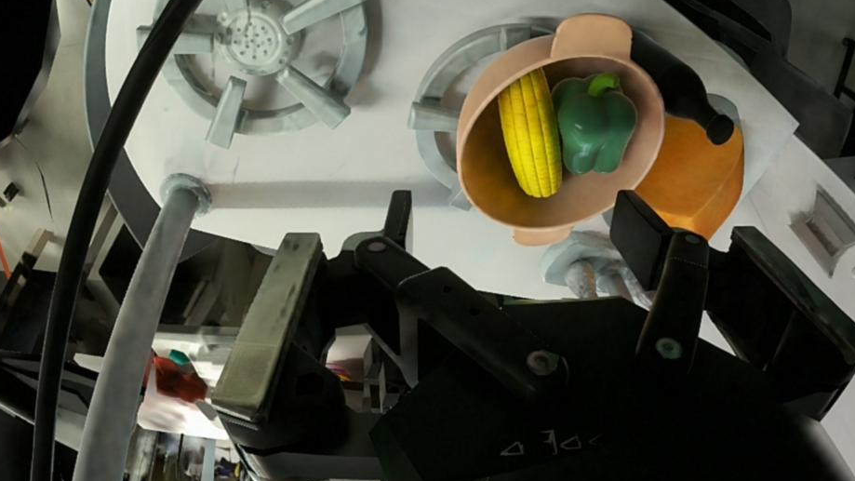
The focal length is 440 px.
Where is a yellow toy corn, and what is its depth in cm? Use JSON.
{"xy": [516, 113], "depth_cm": 22.0}
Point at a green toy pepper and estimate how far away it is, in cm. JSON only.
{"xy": [577, 109], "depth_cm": 21.4}
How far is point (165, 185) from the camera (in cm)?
29.3
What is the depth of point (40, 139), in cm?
114.6
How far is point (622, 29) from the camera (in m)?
0.17
